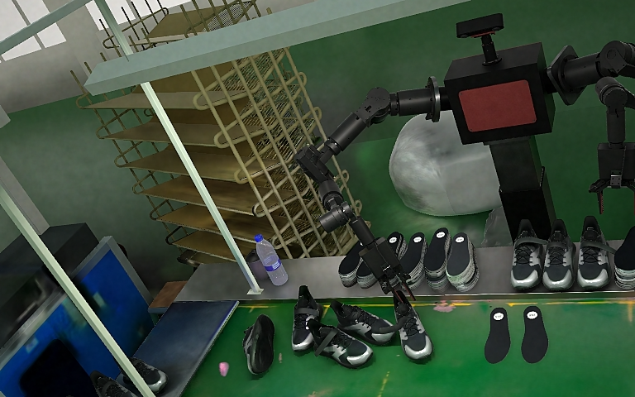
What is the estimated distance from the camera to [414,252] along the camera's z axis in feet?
7.404

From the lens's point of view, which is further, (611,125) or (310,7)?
(611,125)

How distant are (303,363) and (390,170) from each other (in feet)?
5.695

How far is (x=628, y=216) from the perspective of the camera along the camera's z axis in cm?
319.0

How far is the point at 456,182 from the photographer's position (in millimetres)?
3426

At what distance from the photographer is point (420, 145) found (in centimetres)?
352.0

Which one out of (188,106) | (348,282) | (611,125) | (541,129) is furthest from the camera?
(188,106)

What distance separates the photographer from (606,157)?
1.776 metres

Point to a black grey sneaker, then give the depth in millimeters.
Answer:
[421,344], 1954 millimeters

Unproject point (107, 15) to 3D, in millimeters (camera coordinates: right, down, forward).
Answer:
(-650, -568, 1988)

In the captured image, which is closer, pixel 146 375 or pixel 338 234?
pixel 146 375

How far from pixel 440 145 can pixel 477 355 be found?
172.2 cm

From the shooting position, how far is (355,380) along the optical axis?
78.88 inches

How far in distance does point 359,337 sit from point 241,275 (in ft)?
2.408

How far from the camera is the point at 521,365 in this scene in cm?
181.6

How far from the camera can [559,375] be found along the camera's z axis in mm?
1744

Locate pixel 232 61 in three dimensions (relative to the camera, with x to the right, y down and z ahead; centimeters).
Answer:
(-37.8, -61.0, 285.6)

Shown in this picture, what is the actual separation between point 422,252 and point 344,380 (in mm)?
528
